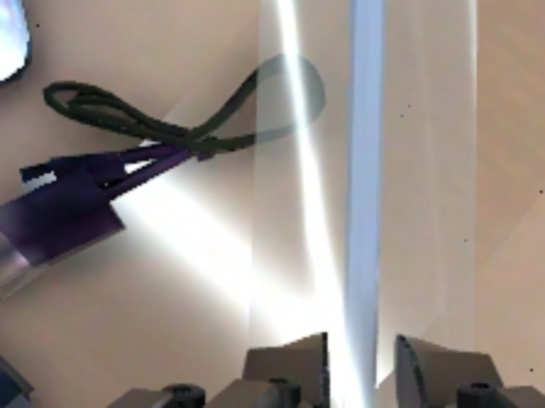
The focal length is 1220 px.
How much is the distance from point 277,401 to point 284,406 in centimeters? Reply in plain English.
I'd say 0.8 cm.
How much is the distance from point 86,182 to point 1,213 in centimeters? Reply in plain English.
I'd say 2.1 cm.
How much is the distance from point 147,179 to point 23,245 in centimeters? Reply in plain English.
I'd say 3.2 cm.
Quick one: point 1,213 or point 284,406, which is farther out from the camera? Reply in plain English.
Point 1,213, I'd say.
Estimate the distance between the camera and point 86,182. In centimeters, please. Reply in plain English.
About 28.2 cm from the camera.
Is it more than 59 cm from the camera to point 147,179? Return a boolean.
false
Tell me the distance from the camera to point 155,394. In centimeters, please. Reply in plain English.
Somewhere near 14.8 cm.
